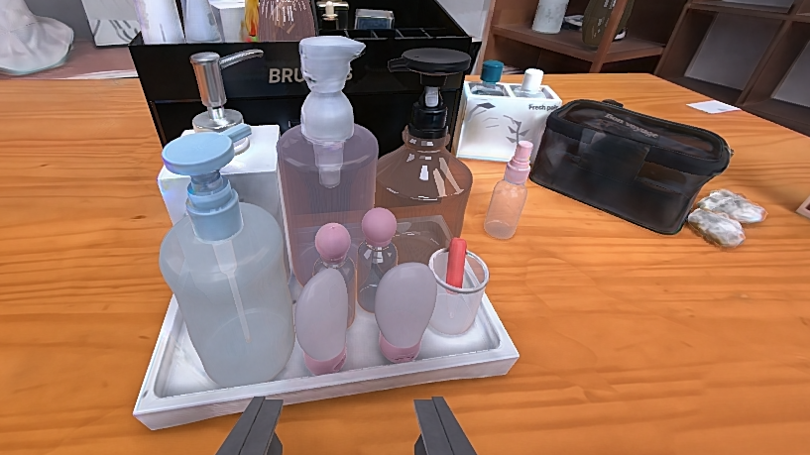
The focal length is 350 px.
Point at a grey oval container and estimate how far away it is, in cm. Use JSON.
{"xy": [412, 301], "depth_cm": 22.4}
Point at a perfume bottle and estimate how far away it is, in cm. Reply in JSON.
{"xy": [276, 16], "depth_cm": 30.4}
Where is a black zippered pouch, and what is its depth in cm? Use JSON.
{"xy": [663, 177], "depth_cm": 37.5}
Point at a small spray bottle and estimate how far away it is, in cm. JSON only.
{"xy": [503, 225], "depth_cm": 37.2}
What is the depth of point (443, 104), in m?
0.26
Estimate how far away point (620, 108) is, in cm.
46.3
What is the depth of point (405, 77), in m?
0.34
